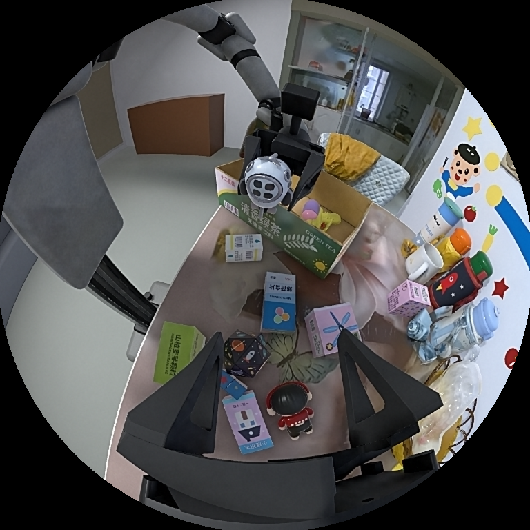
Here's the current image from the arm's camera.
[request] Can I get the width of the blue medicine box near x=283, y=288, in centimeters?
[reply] 5.1 cm
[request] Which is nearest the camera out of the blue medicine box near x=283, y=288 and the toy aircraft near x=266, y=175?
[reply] the toy aircraft
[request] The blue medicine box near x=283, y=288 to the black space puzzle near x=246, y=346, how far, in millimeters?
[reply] 120 mm
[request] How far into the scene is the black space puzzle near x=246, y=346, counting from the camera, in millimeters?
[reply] 210 mm
